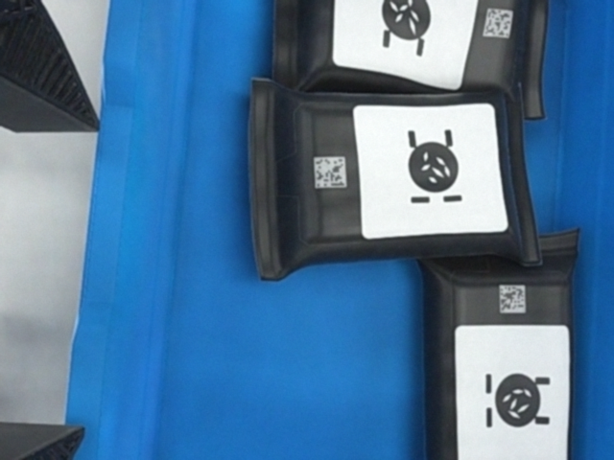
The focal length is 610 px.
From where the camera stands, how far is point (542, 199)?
0.309 metres

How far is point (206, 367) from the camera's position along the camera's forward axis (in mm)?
271

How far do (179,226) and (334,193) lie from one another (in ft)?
0.241

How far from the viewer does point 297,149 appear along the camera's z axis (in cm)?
24.8

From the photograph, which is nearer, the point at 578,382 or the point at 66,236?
the point at 66,236

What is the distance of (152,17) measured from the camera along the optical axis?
20.9 cm

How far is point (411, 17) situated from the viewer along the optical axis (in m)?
0.268

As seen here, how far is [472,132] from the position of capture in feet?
0.857

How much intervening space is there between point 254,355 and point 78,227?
0.096m

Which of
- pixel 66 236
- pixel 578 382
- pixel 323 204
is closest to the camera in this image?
pixel 323 204

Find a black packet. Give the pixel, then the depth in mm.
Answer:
[406, 172], 252 mm

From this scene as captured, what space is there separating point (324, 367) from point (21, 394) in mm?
131

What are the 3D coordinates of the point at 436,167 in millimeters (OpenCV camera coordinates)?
(54, -26, 256)

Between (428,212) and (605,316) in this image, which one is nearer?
(428,212)

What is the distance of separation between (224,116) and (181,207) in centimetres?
4.6

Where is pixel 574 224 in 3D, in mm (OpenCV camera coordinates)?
(130, -3, 298)

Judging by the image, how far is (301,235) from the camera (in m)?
0.245

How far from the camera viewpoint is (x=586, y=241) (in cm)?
29.0
